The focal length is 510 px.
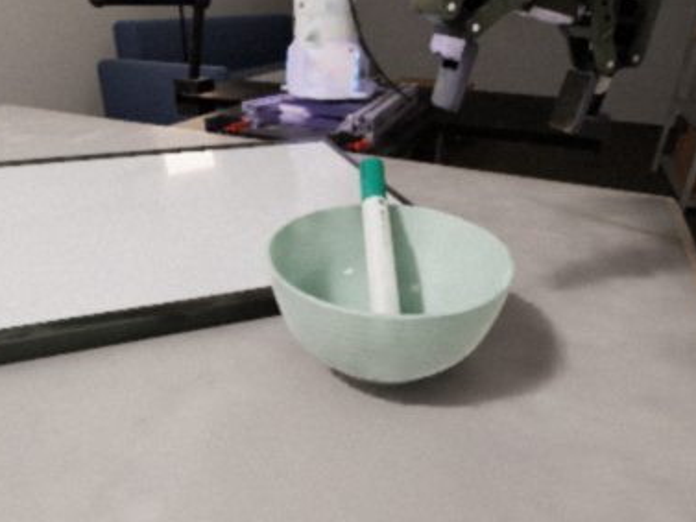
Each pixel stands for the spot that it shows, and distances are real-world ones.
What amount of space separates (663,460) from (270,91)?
131.1 cm

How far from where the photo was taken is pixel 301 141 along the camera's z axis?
2.484 feet

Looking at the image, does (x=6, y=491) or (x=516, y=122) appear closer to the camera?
(x=6, y=491)

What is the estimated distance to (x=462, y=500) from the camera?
0.813 feet

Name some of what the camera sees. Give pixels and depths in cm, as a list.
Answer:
- marker (381,281): 32.8 cm
- green bowl (324,255): 37.2 cm

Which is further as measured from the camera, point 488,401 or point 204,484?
point 488,401

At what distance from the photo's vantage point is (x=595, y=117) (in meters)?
1.00

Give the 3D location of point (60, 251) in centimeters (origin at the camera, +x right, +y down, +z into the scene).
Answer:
(-24.5, -0.8, 42.2)

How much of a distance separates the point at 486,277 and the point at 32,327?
0.30 metres

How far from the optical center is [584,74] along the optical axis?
31.7cm

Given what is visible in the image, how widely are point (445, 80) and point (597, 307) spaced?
0.23 metres

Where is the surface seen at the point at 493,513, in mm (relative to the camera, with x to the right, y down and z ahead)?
(67, 116, 243)

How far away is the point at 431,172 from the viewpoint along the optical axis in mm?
690

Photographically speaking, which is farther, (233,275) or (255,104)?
(255,104)

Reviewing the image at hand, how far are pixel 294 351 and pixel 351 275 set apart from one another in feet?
0.25

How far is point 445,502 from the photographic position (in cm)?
24.7

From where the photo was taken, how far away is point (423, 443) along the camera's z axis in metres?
0.28

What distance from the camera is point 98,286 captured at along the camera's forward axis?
0.38m
